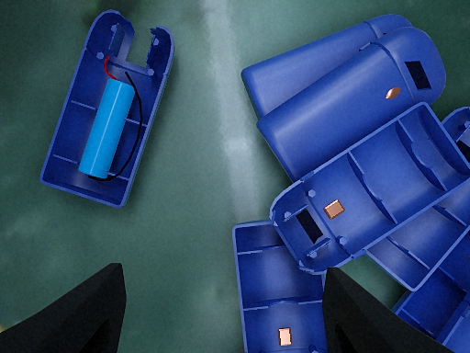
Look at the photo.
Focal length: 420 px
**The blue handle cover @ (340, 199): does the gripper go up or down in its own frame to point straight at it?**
down

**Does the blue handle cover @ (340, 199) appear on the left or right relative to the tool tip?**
right

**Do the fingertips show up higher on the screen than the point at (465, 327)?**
yes

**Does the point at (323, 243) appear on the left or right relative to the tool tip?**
right

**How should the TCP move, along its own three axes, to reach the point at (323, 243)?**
4.3 cm to the right, 3.7 cm down, 6.8 cm forward

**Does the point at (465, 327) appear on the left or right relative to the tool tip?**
right

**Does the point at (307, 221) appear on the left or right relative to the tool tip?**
right

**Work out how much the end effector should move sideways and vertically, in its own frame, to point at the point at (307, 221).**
3.8 cm to the right, 3.5 cm down

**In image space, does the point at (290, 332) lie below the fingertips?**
yes

